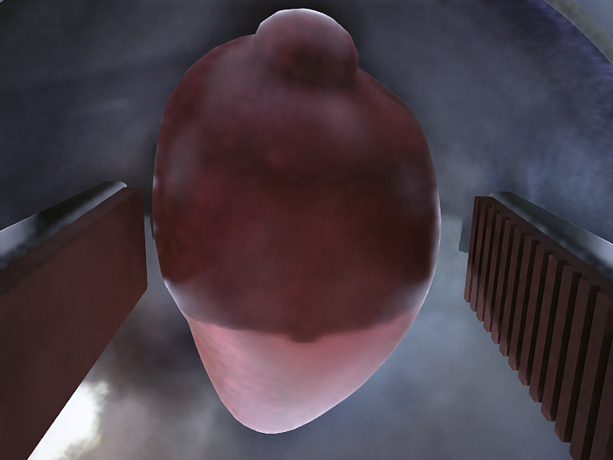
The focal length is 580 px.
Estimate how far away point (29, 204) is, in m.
0.104
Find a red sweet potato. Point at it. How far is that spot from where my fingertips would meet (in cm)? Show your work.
Where the fingertips would meet: pixel (307, 235), depth ≈ 10.9 cm
Red sweet potato: pixel (279, 220), depth ≈ 7.4 cm
Ahead = object depth − fingertip depth = 7.4 − 10.9 = -3.5 cm
Right of the fingertips ≈ -0.4 cm
Down from the fingertips ≈ -0.2 cm
Straight-line distance = √(ahead² + right² + down²) = √((-3.5)² + (-0.4)² + (-0.2)²) = 3.5 cm
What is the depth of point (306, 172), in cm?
7.3
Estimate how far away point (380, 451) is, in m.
0.133
